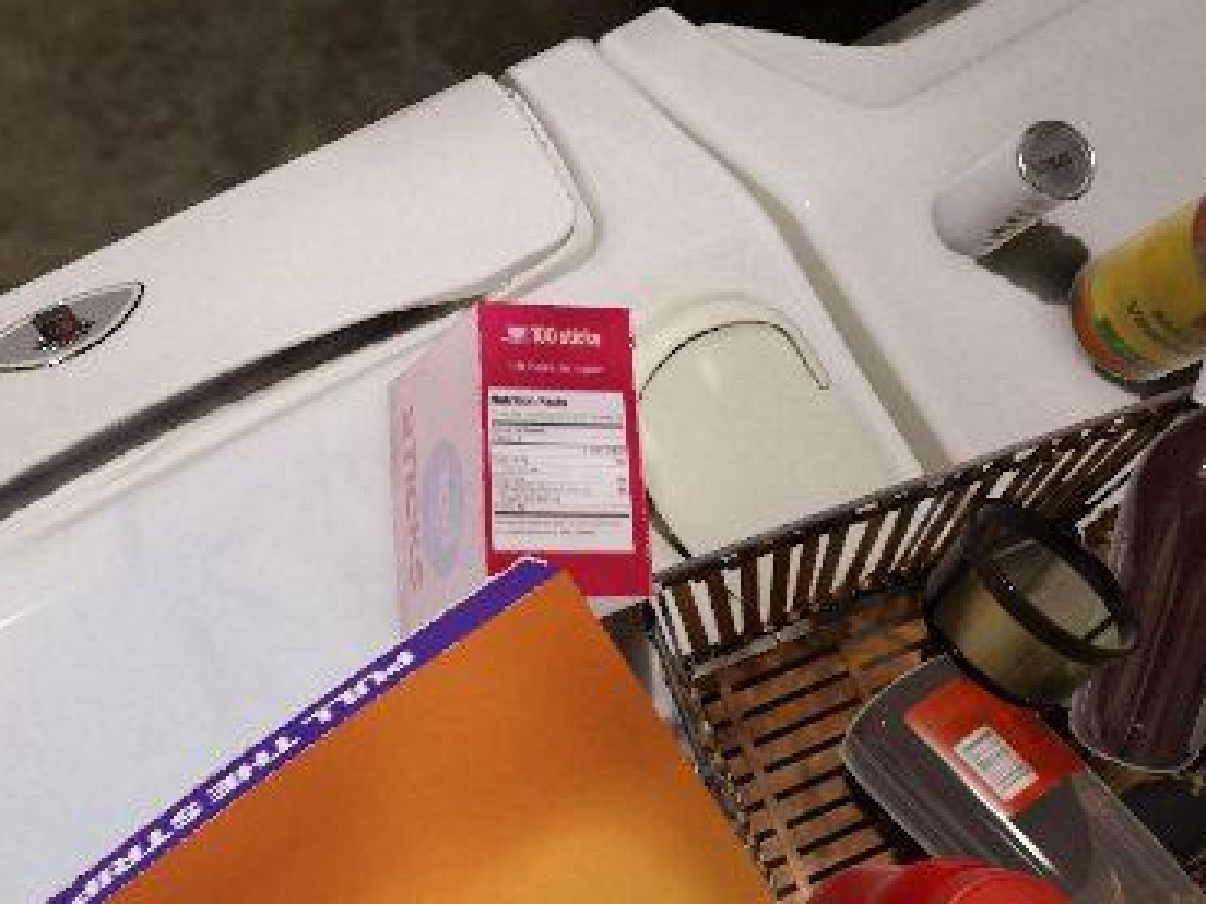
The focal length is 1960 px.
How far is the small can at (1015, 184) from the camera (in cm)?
101.9
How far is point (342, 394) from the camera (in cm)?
91.7
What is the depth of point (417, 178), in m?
1.006
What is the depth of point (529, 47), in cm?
201.9
